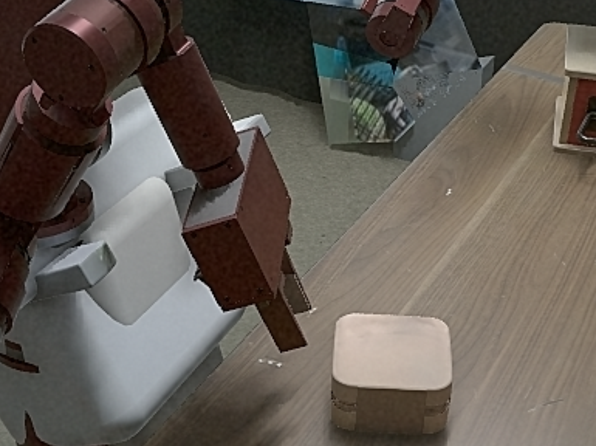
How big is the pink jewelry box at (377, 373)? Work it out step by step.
Real span ≈ 9.8 cm
Edges: (331, 371), (451, 377)
Span in the image = √((451 - 331)² + (377 - 371)²) = 120 px
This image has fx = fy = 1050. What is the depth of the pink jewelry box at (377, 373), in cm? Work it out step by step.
Depth = focal length · real span / span in the image = 1050 · 9.8 / 120 = 85.8 cm
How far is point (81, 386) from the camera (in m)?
1.164
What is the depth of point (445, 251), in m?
1.095
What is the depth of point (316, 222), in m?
2.758
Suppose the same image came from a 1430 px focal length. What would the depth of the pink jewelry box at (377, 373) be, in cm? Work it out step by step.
Depth = focal length · real span / span in the image = 1430 · 9.8 / 120 = 116.8 cm
